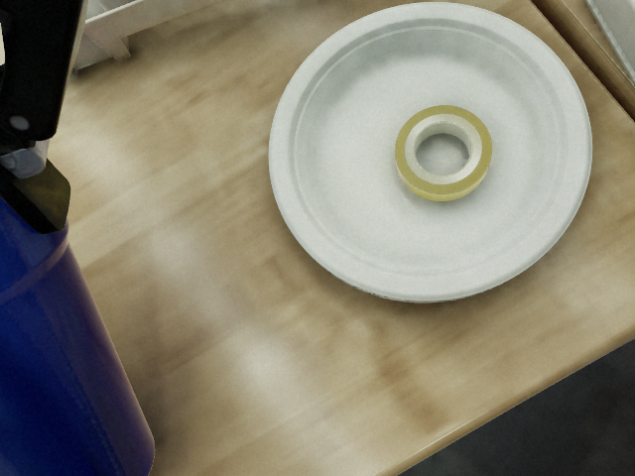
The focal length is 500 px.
The range offset of the point at <101, 117> beyond the round white dish at <366, 214> is five centimetres.
The camera is separated from the point at <141, 74> by thirty-one centimetres.
From the look of it, the yellow tape roll at <464, 177> is twenty-four centimetres from the camera.
